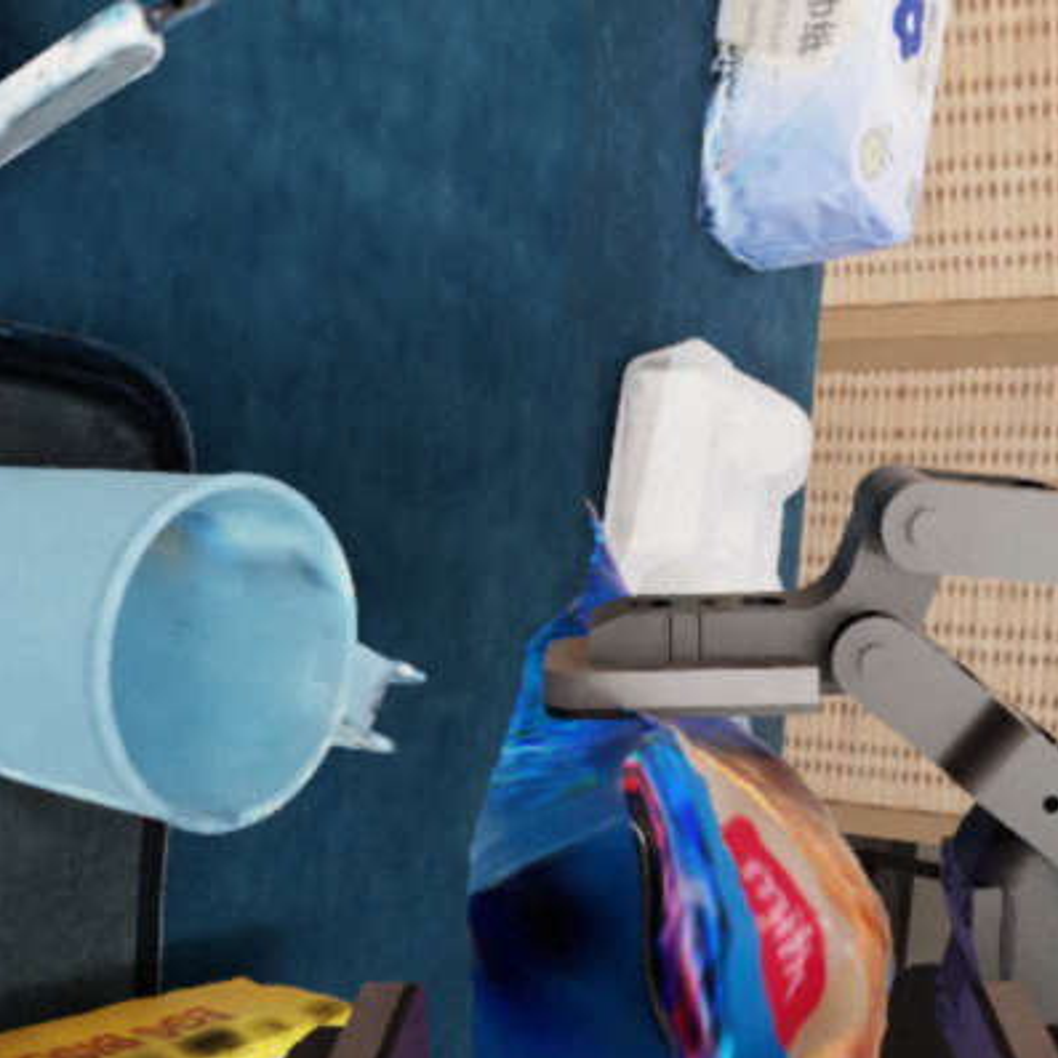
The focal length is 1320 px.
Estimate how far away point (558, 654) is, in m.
0.187
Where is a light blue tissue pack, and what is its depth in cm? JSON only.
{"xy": [784, 83], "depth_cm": 67.4}
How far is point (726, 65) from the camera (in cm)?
69.5
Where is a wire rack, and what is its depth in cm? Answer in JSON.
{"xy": [17, 118], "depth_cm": 30.1}
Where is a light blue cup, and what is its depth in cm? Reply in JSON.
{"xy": [214, 707], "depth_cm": 31.9}
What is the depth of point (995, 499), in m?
0.172
